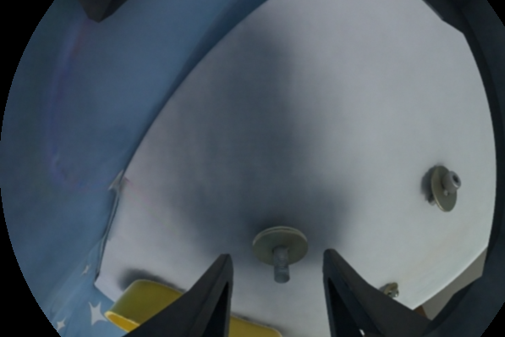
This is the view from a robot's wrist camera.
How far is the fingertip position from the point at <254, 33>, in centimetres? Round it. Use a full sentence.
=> Measured at the fingertips, my distance to the point at <254, 33> is 11 cm.
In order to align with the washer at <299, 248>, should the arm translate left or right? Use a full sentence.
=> Relative to the gripper, the washer at <299, 248> is on the right.
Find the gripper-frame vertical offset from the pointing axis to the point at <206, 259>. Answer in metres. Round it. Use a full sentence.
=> The up/down offset of the point at <206, 259> from the tool axis, in gripper coordinates, is 0.03 m down.
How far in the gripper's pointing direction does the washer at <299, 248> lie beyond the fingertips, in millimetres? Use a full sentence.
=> The gripper's remaining advance to be level with the washer at <299, 248> is 8 mm.
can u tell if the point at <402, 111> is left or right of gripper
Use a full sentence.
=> In the photo, the point at <402, 111> is found to the right of the gripper.
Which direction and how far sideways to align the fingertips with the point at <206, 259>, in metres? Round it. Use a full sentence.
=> Measured left/right from the fingertips, the point at <206, 259> sits 0.05 m left.
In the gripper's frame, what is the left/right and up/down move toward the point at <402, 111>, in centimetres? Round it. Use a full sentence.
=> The in-plane displacement from the gripper axis to the point at <402, 111> amounts to 7 cm right and 8 cm up.
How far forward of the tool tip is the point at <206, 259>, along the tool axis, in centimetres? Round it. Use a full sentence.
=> The approach depth from the fingertips to the point at <206, 259> is about 2 cm.
